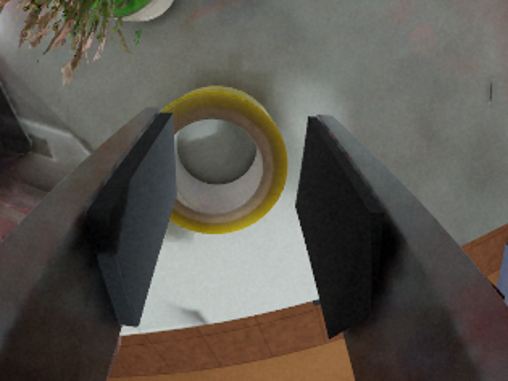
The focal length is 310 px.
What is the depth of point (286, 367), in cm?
156.9
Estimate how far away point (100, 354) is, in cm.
3.4
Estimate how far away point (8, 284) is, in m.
0.021
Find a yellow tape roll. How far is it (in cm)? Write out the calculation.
Pixel: (223, 213)
Opposite edges: (222, 87), (231, 232)
Size in the image = √((231 - 222)² + (232 - 87)²) = 145 px
Actual size ≈ 11.8 cm
Depth = focal length × actual size / size in the image = 310 × 11.8 / 145 = 25.2 cm
